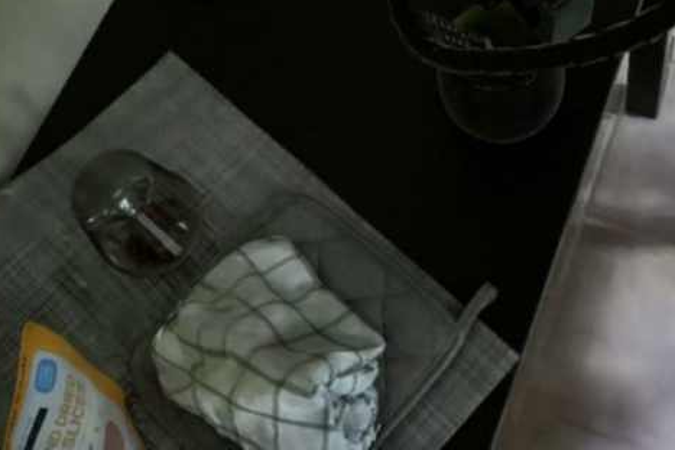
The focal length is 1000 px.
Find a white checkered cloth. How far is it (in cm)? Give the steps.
Pixel: (273, 355)
Endpoints: (216, 428), (345, 302)
Size in pixels = sqrt((345 - 216)^2 + (428 - 302)^2) = 180 px
Actual size: about 13.6 cm
Depth = focal length * actual size / size in pixels = 1000 * 13.6 / 180 = 75.6 cm
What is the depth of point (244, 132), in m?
0.912
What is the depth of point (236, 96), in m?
0.934
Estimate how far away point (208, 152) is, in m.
0.909
